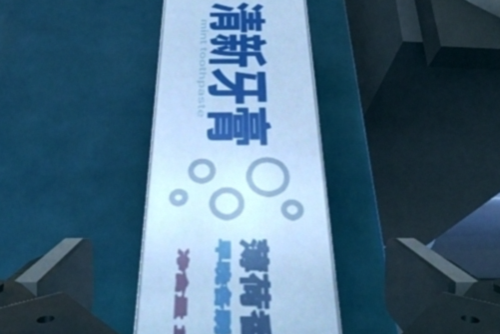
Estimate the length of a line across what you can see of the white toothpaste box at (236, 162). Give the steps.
Physical span ≈ 5.7 cm
Opposite edges: (148, 162), (324, 162)
Span in pixels = 324 - 148 = 176 px
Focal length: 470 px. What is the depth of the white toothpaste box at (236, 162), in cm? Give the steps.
Depth = focal length · physical span / span in pixels = 470 · 5.7 / 176 = 15.2 cm
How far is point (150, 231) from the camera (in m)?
0.14
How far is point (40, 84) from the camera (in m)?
0.21
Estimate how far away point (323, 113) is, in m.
0.21
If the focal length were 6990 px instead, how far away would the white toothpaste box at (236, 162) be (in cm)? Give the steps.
Depth = focal length · physical span / span in pixels = 6990 · 5.7 / 176 = 226.4 cm
